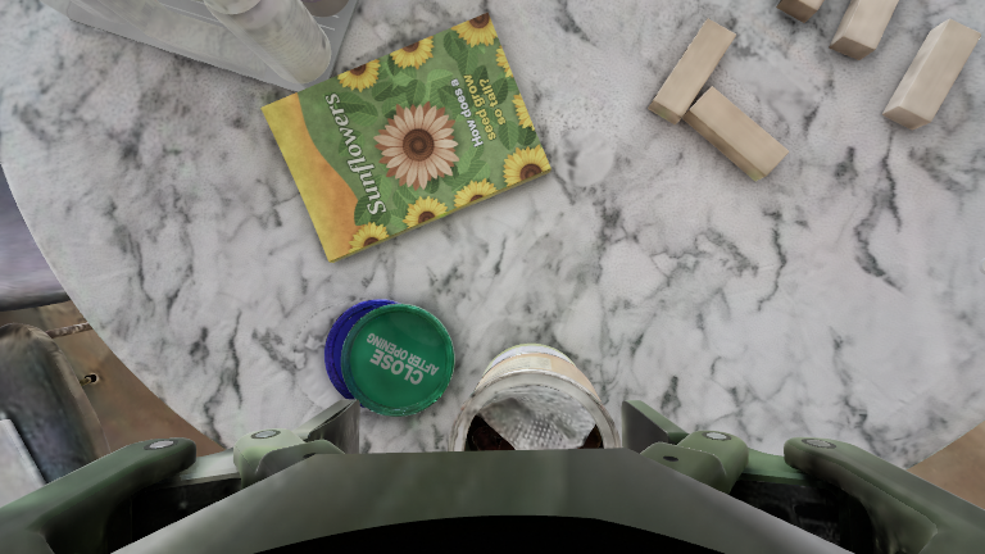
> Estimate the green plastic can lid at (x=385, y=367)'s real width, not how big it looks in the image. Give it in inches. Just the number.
3.4
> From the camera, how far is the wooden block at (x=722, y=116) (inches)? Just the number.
12.4
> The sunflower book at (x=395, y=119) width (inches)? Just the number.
5.1
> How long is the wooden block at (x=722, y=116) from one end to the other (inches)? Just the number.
2.9
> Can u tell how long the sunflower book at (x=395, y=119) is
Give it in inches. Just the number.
7.5
